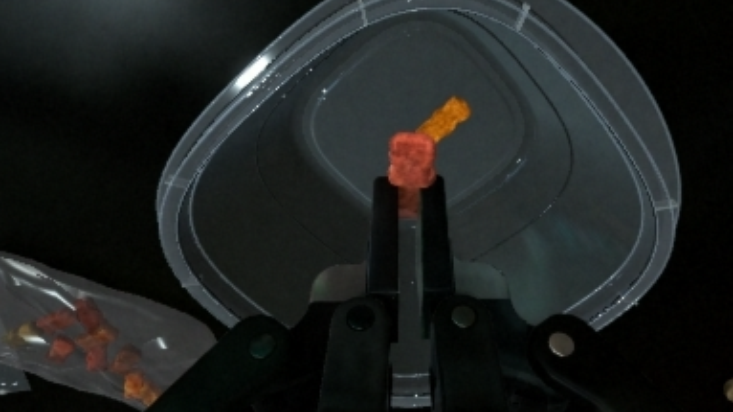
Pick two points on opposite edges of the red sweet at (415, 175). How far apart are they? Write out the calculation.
True span ≈ 1.2 cm
Opposite edges: (388, 175), (436, 175)
Span in the image = 436 - 388 = 48 px
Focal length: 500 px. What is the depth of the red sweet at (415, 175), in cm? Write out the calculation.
Depth = focal length × true span / span in the image = 500 × 1.2 / 48 = 12.5 cm
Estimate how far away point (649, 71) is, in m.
0.232
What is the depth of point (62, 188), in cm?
26.4
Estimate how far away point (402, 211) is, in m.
0.138
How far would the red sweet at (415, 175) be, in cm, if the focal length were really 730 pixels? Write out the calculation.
Depth = focal length × true span / span in the image = 730 × 1.2 / 48 = 18.2 cm
